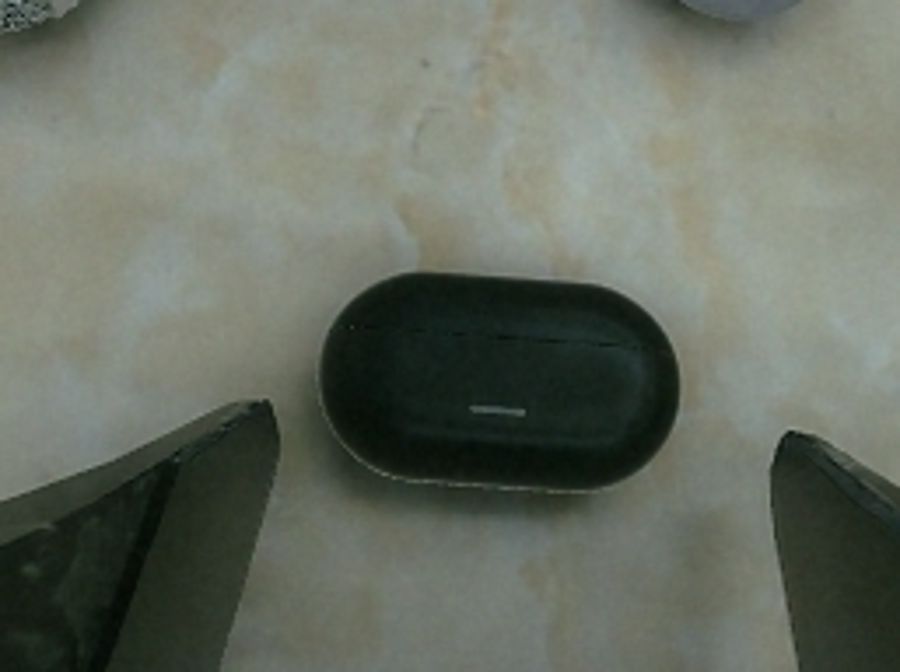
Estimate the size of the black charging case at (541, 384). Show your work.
True span ≈ 6.5 cm
Edge pixels: (319, 368), (678, 395)
Apparent span = √((678 − 319)² + (395 − 368)²) = 360 px
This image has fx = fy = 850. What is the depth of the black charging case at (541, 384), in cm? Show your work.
Distance from the camera = focal length × true span / apparent span = 850 × 6.5 / 360 = 15.3 cm
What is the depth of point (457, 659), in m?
0.165
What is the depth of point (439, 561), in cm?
16.9
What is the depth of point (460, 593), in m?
0.168
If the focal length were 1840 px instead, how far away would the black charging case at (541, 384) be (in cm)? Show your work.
Distance from the camera = focal length × true span / apparent span = 1840 × 6.5 / 360 = 33.2 cm
